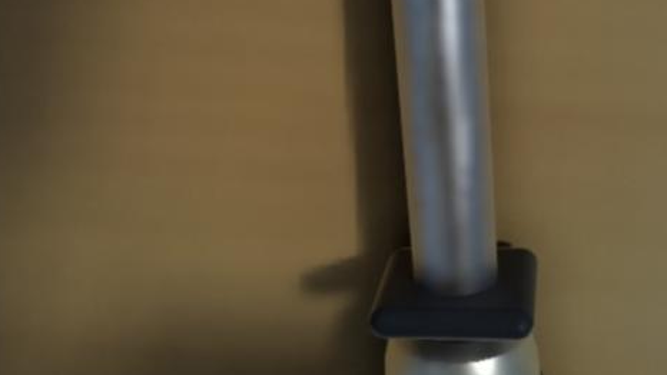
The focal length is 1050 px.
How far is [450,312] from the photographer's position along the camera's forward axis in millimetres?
119

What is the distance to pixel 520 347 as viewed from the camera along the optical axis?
12.4 centimetres

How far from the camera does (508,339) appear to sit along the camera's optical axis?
0.389 ft

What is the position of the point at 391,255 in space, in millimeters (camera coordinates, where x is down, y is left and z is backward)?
(9, -7, -136)

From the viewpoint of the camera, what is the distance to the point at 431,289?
0.123 meters

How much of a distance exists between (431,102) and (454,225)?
1.5 centimetres

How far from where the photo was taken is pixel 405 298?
0.402 ft

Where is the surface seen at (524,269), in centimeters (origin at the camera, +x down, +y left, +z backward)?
(1.0, -2.3, -12.6)

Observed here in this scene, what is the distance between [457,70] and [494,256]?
24mm

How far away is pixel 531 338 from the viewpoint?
0.127 m

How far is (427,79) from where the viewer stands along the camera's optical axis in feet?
0.370

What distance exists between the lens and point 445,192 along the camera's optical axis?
11.7 centimetres
